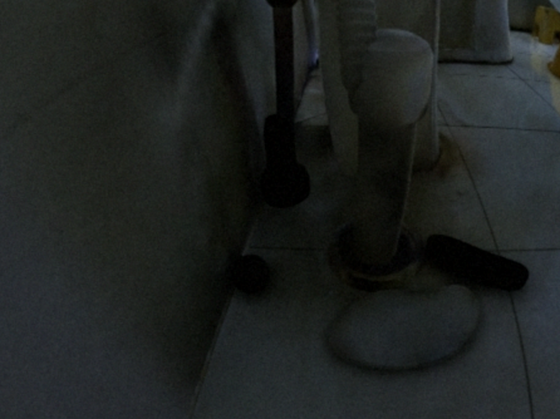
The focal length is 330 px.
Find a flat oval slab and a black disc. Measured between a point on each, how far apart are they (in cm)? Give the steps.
Flat oval slab: pixel (427, 323), depth ≈ 26.5 cm
Black disc: pixel (244, 269), depth ≈ 33.5 cm
Gap in the image plane ≈ 17.3 cm
Depth gap = 33.5 - 26.5 = 7.0 cm
Distance = sqrt(gap in the image plane^2 + depth gap^2) = sqrt(17.3^2 + 7.0^2) = 18.7 cm
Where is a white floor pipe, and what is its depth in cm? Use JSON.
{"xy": [387, 78], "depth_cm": 19.7}
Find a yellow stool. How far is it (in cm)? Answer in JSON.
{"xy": [544, 33], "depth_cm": 92.6}
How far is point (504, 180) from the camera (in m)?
0.400
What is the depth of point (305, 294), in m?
0.328
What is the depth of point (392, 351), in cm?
25.2
